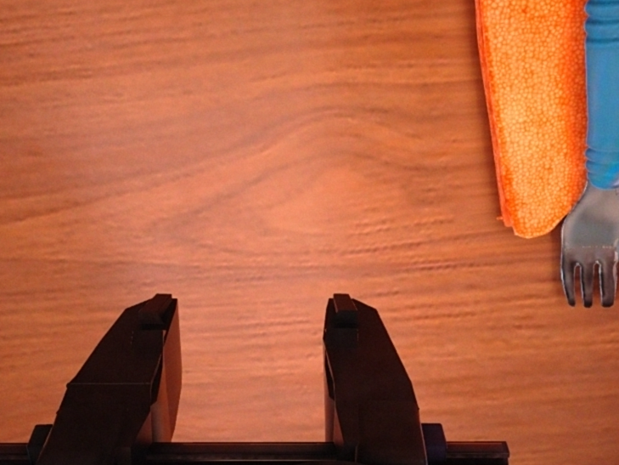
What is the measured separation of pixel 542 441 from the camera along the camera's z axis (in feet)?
1.08

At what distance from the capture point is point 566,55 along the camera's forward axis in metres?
0.24

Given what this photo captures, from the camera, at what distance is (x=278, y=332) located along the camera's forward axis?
0.30m

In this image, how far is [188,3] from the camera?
23.9 centimetres

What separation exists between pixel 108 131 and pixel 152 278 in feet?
0.19

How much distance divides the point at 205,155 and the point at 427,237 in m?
0.08

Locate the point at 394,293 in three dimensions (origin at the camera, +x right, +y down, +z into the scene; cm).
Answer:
(3.2, 2.3, 29.3)

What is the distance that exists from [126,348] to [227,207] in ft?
0.40

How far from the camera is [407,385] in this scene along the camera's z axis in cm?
14.6

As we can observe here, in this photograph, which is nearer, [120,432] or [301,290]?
[120,432]

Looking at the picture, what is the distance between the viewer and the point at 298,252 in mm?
283

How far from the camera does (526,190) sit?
261 millimetres

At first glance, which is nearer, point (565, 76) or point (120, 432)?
point (120, 432)

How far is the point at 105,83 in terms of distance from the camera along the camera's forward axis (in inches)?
9.91

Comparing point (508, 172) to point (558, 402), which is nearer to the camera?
point (508, 172)

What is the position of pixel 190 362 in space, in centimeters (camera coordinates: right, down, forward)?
(-4.7, 5.1, 30.8)

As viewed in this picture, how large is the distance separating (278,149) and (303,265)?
0.05 meters
